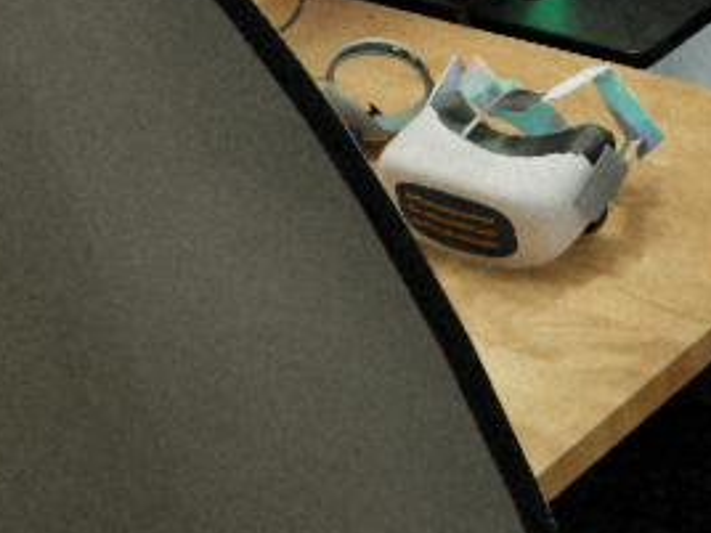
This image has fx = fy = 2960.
- Distance of the white headset near (439, 173) from the lens in m?
- As far as I can tell, the white headset near (439, 173) is 2.3m from the camera.
- Which has the larger distance to the camera, the point at (454, 133) or the point at (248, 202)?
- Of the point at (454, 133) and the point at (248, 202), the one with the larger depth is the point at (454, 133).
- depth of the point at (295, 300)
I need it in m.
- The point at (295, 300) appears at a camera distance of 1.6m.
